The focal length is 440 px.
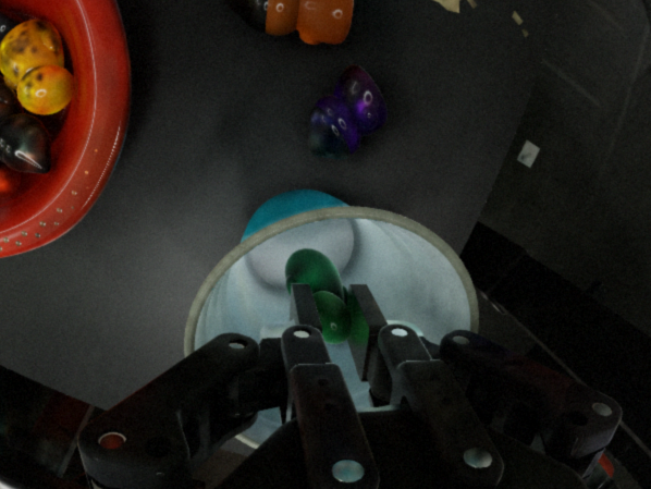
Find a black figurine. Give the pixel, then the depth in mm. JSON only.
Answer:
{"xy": [3, 129], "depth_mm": 164}

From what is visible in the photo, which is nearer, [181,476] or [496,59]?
[181,476]

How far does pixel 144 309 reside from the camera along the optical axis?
247mm

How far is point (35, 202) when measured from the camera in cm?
17.6

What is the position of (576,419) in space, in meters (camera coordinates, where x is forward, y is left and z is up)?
(0.095, -0.064, -0.043)

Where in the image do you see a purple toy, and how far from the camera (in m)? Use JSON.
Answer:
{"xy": [364, 100], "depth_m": 0.205}

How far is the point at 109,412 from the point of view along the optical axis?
0.270 feet

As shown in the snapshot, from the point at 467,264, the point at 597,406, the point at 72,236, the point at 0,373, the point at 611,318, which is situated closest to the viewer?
the point at 597,406

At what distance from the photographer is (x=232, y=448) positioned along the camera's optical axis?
29.0 cm

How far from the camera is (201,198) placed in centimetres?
23.2

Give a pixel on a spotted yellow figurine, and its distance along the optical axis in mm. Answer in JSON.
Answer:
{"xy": [36, 87], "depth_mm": 162}

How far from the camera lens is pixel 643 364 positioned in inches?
13.04

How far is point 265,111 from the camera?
0.733 ft

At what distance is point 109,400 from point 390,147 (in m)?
0.242

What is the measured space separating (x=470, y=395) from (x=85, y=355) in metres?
0.233

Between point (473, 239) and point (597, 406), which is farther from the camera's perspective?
point (473, 239)

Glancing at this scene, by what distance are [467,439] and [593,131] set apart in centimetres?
125.6

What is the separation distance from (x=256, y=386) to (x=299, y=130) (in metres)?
0.150

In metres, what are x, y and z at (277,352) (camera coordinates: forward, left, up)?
(0.125, 0.013, -0.031)

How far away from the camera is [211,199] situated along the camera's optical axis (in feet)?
0.766
